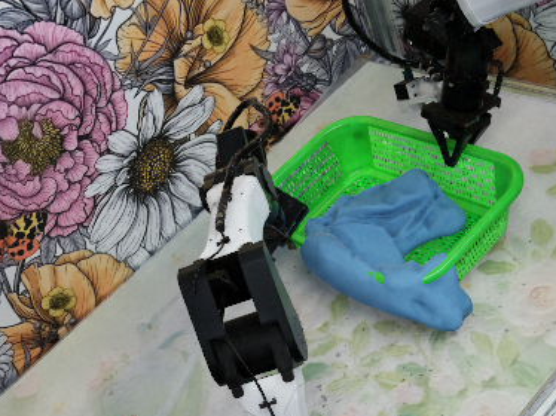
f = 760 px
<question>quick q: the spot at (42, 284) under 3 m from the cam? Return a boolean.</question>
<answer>True</answer>
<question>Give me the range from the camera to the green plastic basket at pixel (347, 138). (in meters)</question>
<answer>1.30 m.</answer>
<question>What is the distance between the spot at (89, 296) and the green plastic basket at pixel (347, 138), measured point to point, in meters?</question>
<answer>0.53 m.</answer>
